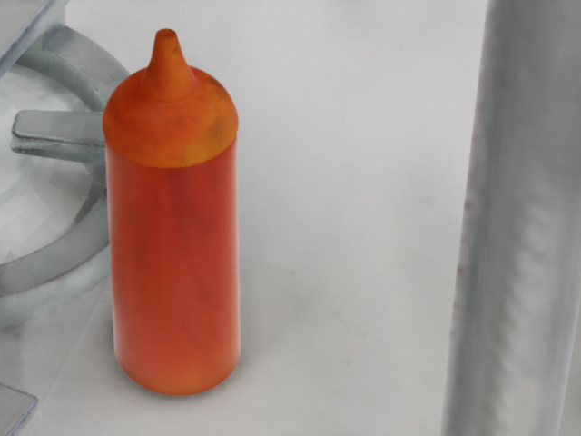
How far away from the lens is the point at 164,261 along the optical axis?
2.269 feet

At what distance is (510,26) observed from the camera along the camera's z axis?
18.41 inches

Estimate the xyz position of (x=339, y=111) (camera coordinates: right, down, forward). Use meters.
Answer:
(0.015, -0.033, 0.811)

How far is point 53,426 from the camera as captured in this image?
2.351 ft

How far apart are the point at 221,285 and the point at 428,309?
0.076 m

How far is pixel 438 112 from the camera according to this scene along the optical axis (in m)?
0.814

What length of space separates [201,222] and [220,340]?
0.046m

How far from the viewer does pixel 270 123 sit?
31.72 inches

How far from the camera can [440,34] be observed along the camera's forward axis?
83.9cm

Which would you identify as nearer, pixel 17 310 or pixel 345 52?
pixel 17 310

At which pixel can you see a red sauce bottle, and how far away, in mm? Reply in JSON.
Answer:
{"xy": [162, 274], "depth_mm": 695}

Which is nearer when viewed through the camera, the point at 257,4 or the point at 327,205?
the point at 327,205

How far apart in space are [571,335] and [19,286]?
0.806ft

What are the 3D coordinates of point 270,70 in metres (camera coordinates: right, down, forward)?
(-0.006, -0.046, 0.823)

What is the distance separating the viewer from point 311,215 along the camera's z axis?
0.779 meters

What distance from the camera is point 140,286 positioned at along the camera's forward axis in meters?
0.701

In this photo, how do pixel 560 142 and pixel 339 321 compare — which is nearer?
pixel 560 142

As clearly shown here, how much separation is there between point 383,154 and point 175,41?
0.149 m
